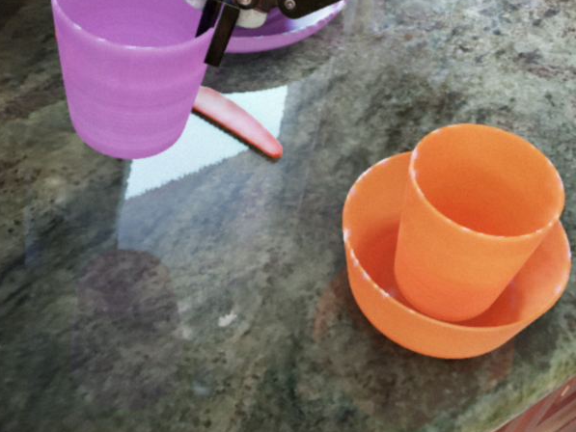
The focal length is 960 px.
Relative to the camera, the orange cup located at (485,223) sits at a depth of 52.1 cm.
From the orange cup located at (485,223) to the red knife located at (213,100) it is 18.6 cm.
In the comparison between the point at (270,46) and the point at (178,45), the closer to the camera is the point at (178,45).
The camera is separated from the red knife located at (213,100) by 59.4 cm.
